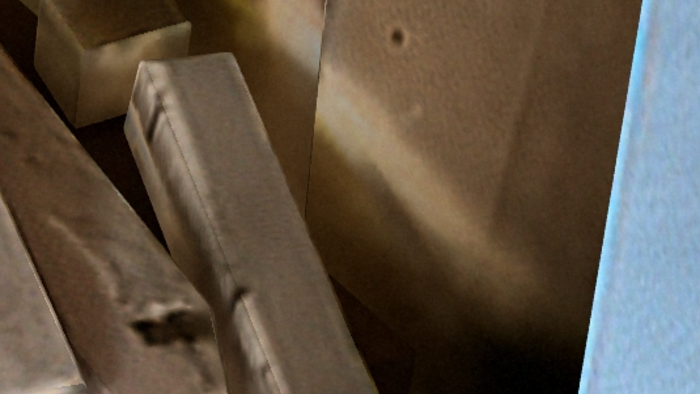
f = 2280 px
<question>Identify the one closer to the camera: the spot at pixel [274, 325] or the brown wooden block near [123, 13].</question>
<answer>The spot at pixel [274, 325]</answer>
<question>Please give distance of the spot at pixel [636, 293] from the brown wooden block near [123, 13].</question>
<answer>0.303 metres</answer>
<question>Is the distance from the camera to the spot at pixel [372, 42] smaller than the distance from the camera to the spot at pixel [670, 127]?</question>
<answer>No</answer>
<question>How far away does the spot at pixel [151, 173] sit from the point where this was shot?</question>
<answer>0.479 metres</answer>
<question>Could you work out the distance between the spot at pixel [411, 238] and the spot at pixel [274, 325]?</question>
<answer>0.057 metres</answer>
